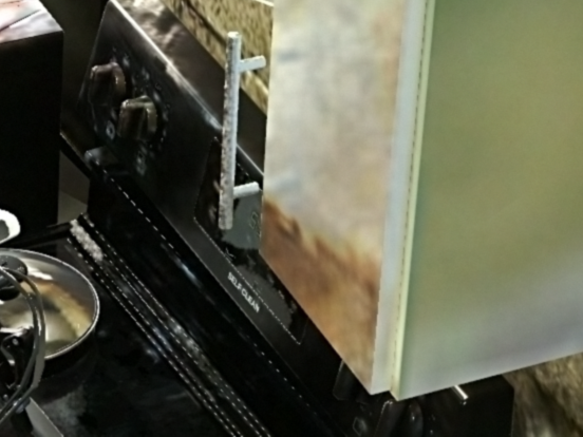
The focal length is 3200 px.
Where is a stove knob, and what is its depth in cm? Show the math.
Pixel: (108, 88)
Endpoints: (105, 105), (110, 63)
Apparent size = sqrt((110 - 105)^2 + (105 - 63)^2) = 42 px
Real size: about 4.7 cm
Distance from the camera = focal length * real size / apparent size = 3200 * 4.7 / 42 = 358.1 cm
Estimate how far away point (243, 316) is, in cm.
327.7
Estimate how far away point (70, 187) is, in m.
3.722
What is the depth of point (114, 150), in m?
3.416
